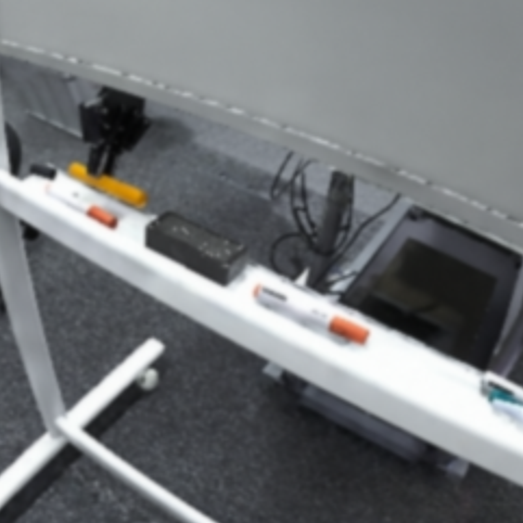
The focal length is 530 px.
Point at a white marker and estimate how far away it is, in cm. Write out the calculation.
Location: (291, 309)
Opposite edges: (254, 289), (331, 323)
Span in pixels = sqrt((331 - 254)**2 + (323 - 289)**2) = 84 px
Real span ~ 9.4 cm
Depth = focal length * real span / span in pixels = 530 * 9.4 / 84 = 59.3 cm
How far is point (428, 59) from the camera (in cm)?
33.7
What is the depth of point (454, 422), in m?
0.48
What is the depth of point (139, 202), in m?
0.66
